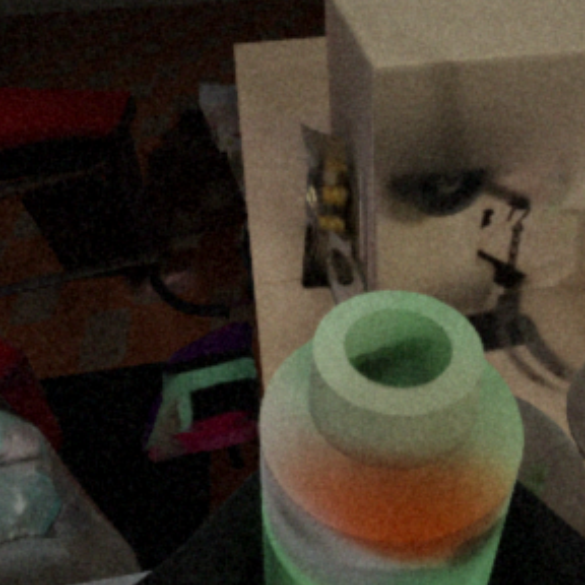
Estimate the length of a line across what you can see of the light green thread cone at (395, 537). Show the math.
True size ≈ 3.6 cm
Opposite edges: (264, 537), (499, 537)
Size in pixels = 499 − 264 = 235 px
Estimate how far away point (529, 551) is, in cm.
7.9
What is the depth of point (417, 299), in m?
0.077
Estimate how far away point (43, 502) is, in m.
0.529
